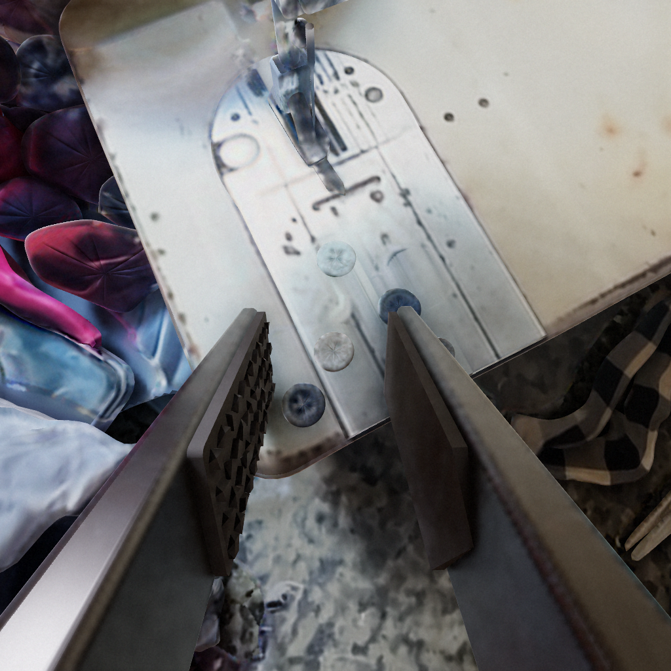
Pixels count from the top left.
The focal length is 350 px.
What depth does the camera see the dark blue disc seen at (308, 400) at?
Answer:
Roughly 0.095 m.
Range to the pink cloth seen at (18, 301)?
Answer:
Roughly 0.128 m.
Let me know the depth of the dark red puff seen at (58, 248).
Answer:
Roughly 0.120 m.
Depth reading at the white disc seen at (339, 255)?
Answer:
Roughly 0.103 m.
